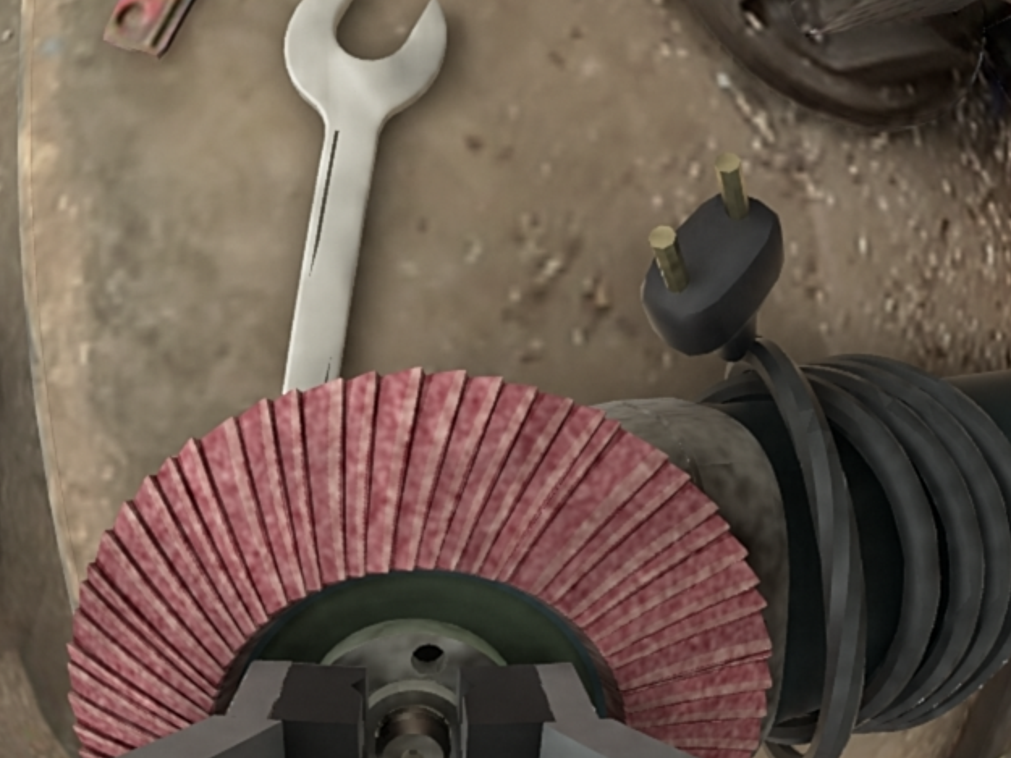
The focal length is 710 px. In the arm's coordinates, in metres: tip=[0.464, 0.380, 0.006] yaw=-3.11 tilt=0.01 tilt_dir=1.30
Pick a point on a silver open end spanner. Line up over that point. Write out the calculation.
Silver open end spanner: at (335, 246)
Going straight down, the gripper lands at: (412, 658)
Error right in the picture ≈ -0.018 m
Error up in the picture ≈ 0.069 m
Picture right, in the arm's axes = (cos(yaw), sin(yaw)) = (cos(-3.11), sin(-3.11)) = (-1.000, -0.032)
Picture up, in the arm's axes = (-sin(yaw), cos(yaw)) = (0.032, -1.000)
Move = error right × picture right + error up × picture up = -0.018 × (-1.000, -0.032) + 0.069 × (0.032, -1.000) = (0.020, -0.068) m
New position = tip + move = (0.464, 0.380) + (0.020, -0.068) = (0.484, 0.312) m
Distance to move = √(0.020² + (-0.068)²) = 0.071 m
Lined up to begin with (within 0.02 m)? 0.071 ≥ 0.02, so no
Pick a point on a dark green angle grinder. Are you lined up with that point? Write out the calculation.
Dark green angle grinder: at (990, 526)
Going straight down, the gripper lands at: (412, 658)
Error right in the picture ≈ 0.100 m
Error up in the picture ≈ 0.020 m
Picture right, in the arm's axes = (cos(yaw), sin(yaw)) = (cos(-3.11), sin(-3.11)) = (-1.000, -0.032)
Picture up, in the arm's axes = (-sin(yaw), cos(yaw)) = (0.032, -1.000)
Move = error right × picture right + error up × picture up = 0.100 × (-1.000, -0.032) + 0.020 × (0.032, -1.000) = (-0.099, -0.023) m
New position = tip + move = (0.464, 0.380) + (-0.099, -0.023) = (0.365, 0.357) m
Distance to move = √((-0.099)² + (-0.023)²) = 0.102 m
Lined up (within 0.02 m)? 0.102 ≥ 0.02, so no
